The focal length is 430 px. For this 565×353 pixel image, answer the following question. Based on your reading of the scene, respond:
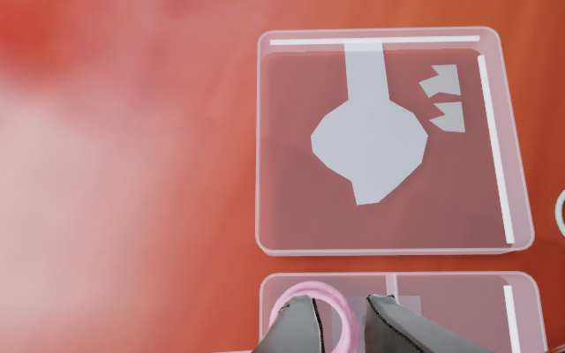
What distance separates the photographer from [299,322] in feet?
0.201

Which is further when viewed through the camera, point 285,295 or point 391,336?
point 285,295

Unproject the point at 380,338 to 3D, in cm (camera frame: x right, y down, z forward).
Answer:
(1.5, 2.5, 6.6)

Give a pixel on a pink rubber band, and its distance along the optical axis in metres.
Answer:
(350, 316), 0.107 metres

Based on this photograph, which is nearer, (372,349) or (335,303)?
(372,349)

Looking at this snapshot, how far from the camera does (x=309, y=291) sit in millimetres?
107

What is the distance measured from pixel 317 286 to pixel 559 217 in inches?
2.79

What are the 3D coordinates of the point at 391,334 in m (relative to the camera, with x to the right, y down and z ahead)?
(0.015, 0.022, 0.060)

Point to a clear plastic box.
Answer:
(432,178)

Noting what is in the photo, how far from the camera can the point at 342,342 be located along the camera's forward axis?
0.109m

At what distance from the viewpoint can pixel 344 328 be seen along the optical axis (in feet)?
0.346

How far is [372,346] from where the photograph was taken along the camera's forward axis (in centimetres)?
7.2

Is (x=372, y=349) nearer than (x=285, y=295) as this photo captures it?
Yes

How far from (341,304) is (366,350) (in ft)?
0.101

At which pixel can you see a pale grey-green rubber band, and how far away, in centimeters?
(559, 220), 12.0 centimeters

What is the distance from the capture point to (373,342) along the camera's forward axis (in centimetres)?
7.1

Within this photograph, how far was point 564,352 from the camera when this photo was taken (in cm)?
7.8

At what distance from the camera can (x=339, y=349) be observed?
0.105 m
